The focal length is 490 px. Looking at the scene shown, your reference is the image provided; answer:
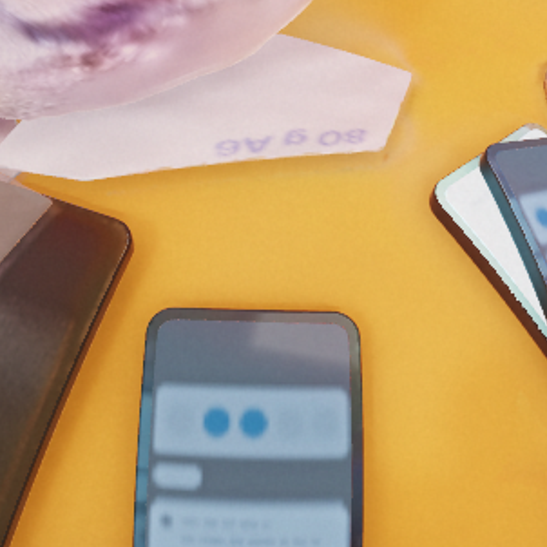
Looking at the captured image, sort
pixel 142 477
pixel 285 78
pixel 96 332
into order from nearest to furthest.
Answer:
pixel 142 477, pixel 96 332, pixel 285 78

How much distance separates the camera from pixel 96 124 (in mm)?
184

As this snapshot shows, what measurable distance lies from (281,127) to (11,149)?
0.363ft

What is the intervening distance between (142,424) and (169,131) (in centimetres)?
11.0

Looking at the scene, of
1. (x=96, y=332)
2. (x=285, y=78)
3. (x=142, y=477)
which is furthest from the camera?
(x=285, y=78)

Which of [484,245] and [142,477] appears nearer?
[142,477]

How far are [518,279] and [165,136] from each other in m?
0.142

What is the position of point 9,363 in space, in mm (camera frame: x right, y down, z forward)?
(-85, 29, 141)

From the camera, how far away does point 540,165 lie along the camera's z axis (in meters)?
0.174

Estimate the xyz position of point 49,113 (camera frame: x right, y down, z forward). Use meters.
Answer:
(-0.088, -0.064, 0.175)

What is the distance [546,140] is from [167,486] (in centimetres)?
19.3

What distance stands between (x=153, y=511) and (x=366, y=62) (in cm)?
19.7

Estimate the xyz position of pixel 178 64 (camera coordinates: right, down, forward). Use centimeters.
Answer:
(-3.3, -7.5, 16.2)

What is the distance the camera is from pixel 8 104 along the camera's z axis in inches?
6.64

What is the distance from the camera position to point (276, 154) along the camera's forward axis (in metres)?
0.178

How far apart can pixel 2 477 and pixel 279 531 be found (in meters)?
0.086

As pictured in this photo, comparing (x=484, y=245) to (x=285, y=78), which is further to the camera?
(x=285, y=78)

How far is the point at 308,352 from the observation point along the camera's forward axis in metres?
0.150

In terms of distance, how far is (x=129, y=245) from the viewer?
0.158m

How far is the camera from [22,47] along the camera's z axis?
0.445 ft

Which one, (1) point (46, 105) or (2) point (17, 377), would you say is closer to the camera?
(2) point (17, 377)

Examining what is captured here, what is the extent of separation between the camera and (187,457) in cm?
13.6

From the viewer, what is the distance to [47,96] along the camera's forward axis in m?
0.161
